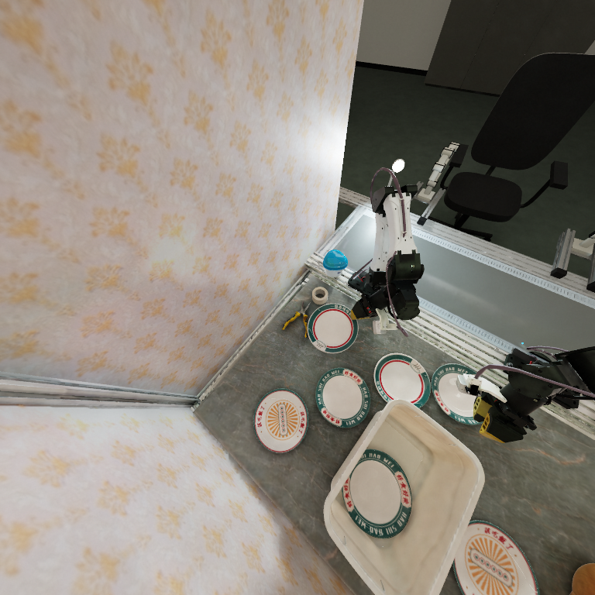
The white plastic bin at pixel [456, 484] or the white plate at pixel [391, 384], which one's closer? The white plastic bin.
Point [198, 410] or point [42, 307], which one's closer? Point [42, 307].
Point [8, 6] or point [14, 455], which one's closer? Point [8, 6].
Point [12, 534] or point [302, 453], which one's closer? Point [12, 534].
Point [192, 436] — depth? 601 mm.
